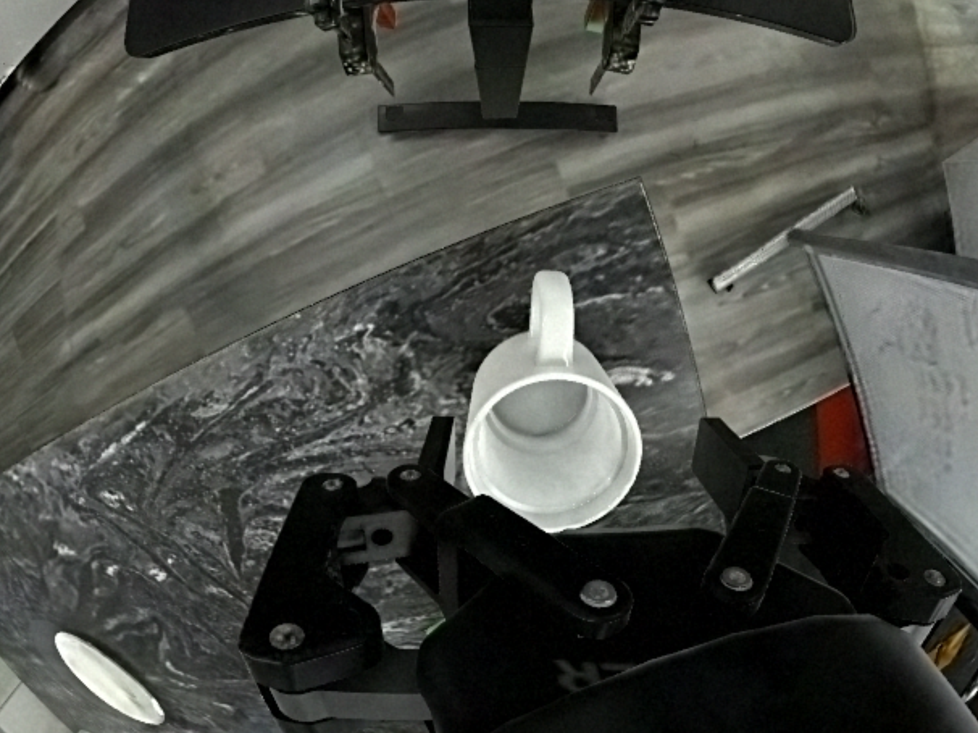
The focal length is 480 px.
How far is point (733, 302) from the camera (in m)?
1.282
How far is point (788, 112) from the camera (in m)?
1.114
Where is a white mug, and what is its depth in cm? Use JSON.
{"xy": [536, 435], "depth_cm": 32.3}
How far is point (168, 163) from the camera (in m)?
1.197
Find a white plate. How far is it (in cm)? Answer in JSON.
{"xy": [129, 701], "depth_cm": 51.2}
